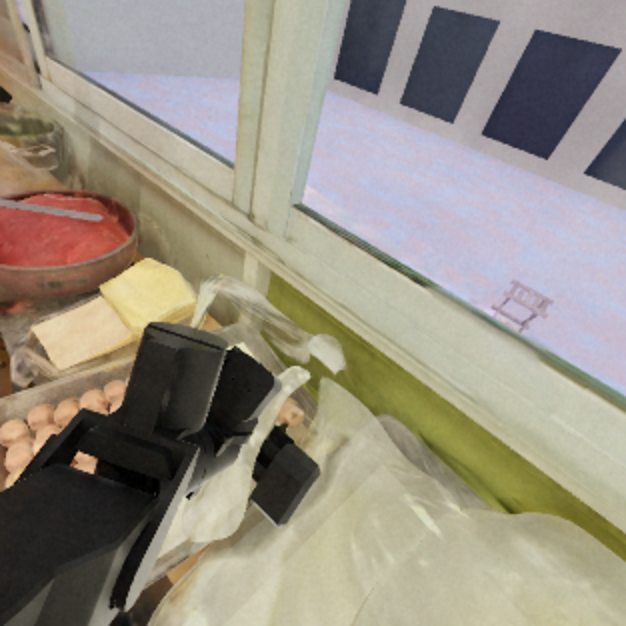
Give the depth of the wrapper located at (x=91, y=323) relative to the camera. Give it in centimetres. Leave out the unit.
44.9
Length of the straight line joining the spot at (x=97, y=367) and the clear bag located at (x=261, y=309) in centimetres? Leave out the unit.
22.2
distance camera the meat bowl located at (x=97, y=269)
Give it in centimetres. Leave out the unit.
49.3
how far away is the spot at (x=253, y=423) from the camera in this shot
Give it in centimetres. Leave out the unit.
28.5
